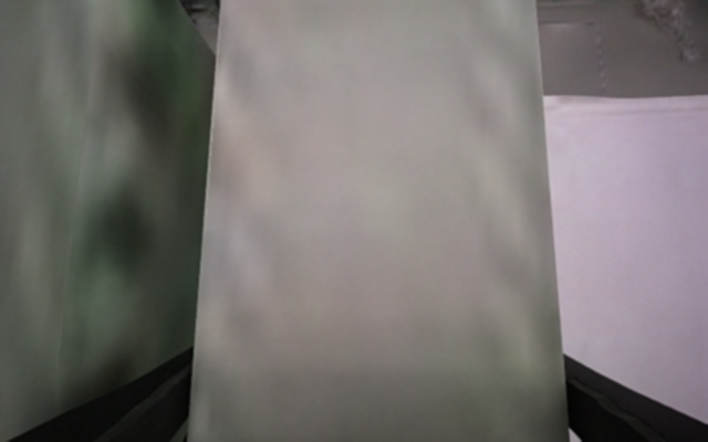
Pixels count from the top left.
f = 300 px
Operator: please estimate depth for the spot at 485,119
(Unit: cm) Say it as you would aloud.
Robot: Seven centimetres
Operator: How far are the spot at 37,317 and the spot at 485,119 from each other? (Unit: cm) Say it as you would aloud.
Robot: Ten centimetres
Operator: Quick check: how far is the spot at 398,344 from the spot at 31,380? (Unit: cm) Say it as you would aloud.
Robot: Seven centimetres
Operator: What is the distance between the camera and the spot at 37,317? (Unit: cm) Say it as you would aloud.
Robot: Six centimetres
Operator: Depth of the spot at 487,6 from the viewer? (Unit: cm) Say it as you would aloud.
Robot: Seven centimetres
